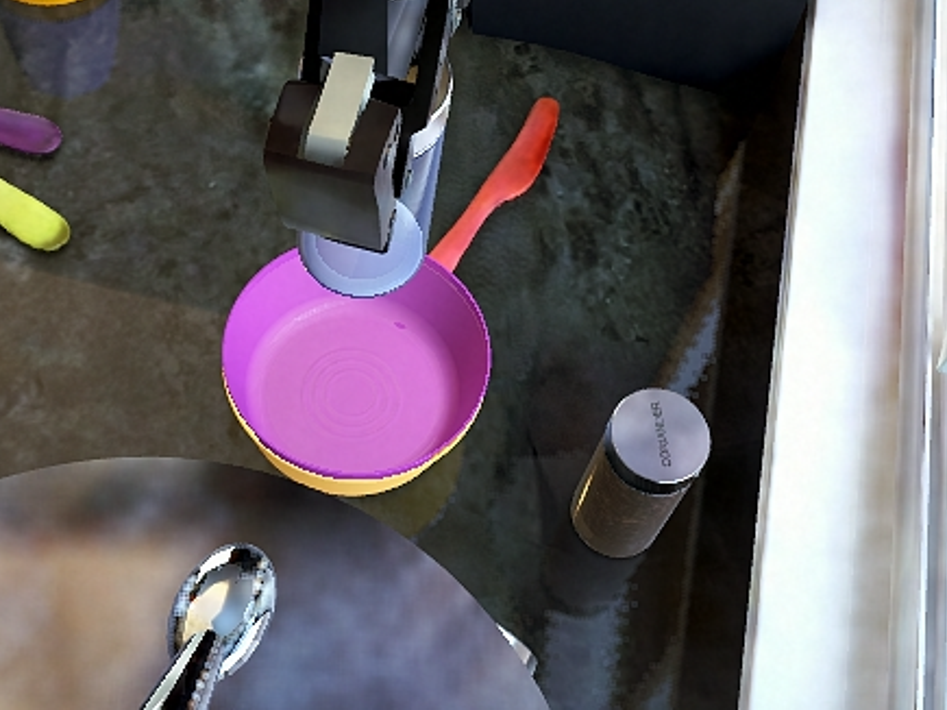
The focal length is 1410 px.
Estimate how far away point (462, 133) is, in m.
0.78
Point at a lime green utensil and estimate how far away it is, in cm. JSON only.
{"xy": [9, 201], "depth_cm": 70.7}
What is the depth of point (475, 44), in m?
0.82
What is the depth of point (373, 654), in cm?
28.0
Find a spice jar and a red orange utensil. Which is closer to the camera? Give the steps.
Spice jar: at (610, 528), depth ≈ 63.0 cm
Red orange utensil: at (510, 175), depth ≈ 76.3 cm
Comparison: 63.0 < 76.3
Answer: spice jar
